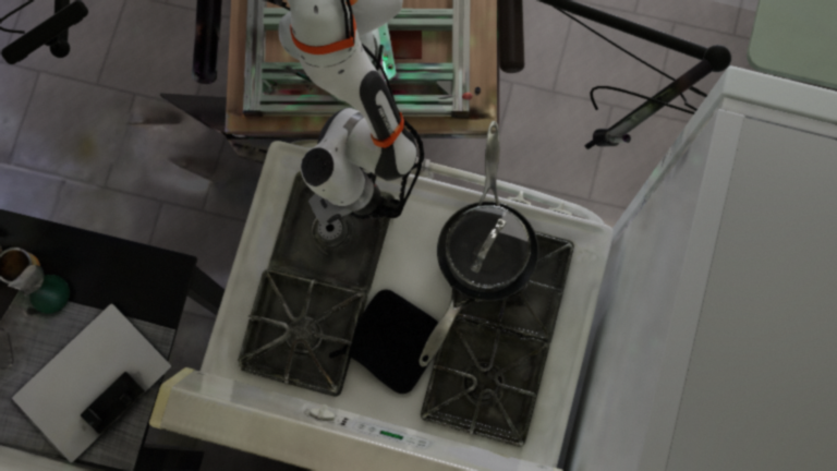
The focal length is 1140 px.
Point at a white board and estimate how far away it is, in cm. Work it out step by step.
Pixel: (102, 357)
Edge pixels: (41, 430), (142, 334)
Size in pixels = sqrt((142 - 41)^2 + (430 - 334)^2) = 139 px
Real size: about 30.1 cm
Distance from the camera = focal length * real size / size in pixels = 1140 * 30.1 / 139 = 246.9 cm
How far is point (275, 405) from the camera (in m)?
2.138
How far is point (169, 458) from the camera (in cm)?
284.1
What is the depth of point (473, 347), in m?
2.389
